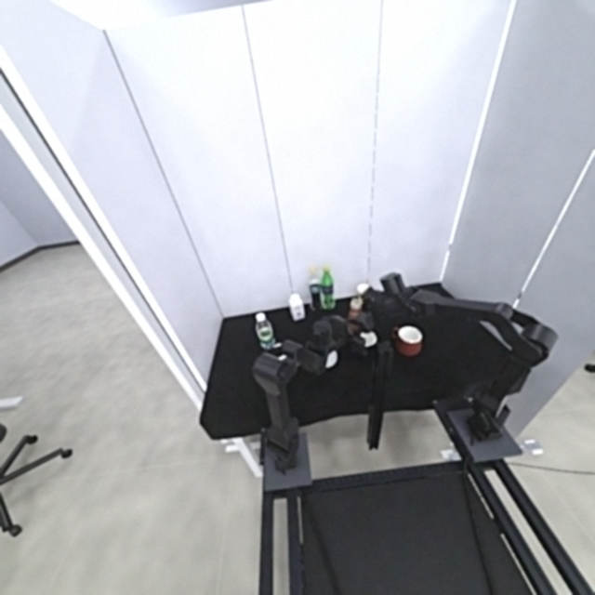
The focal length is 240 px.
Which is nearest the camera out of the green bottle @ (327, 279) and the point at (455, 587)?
the point at (455, 587)
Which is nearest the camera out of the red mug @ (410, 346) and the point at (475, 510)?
the point at (475, 510)
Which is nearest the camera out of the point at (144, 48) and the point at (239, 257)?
the point at (144, 48)
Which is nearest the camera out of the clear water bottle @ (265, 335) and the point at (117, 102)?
the point at (117, 102)
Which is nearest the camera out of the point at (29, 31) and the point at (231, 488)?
the point at (29, 31)
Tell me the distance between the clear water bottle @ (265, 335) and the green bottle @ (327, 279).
around 15.5 inches
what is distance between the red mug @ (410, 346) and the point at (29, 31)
around 50.5 inches
